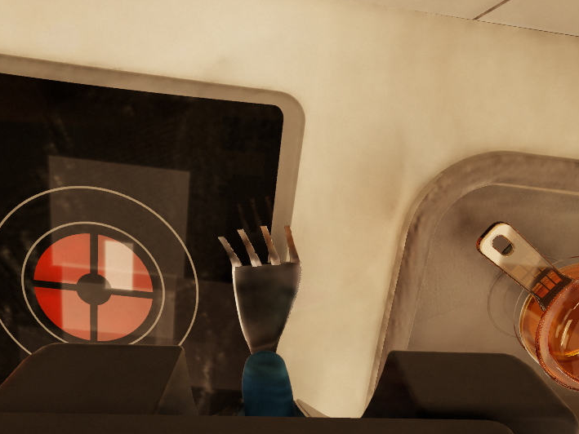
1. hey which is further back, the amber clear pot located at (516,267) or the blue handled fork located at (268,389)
the amber clear pot
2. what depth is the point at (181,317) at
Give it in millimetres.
I'd say 154 millimetres.
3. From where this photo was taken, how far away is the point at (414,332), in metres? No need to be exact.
Its depth is about 0.24 metres.
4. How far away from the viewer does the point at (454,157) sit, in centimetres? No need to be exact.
15 centimetres or so.
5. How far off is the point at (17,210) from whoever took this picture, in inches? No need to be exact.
6 inches, roughly.
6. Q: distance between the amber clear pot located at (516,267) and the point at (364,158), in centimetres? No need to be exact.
Straight line: 13 centimetres.
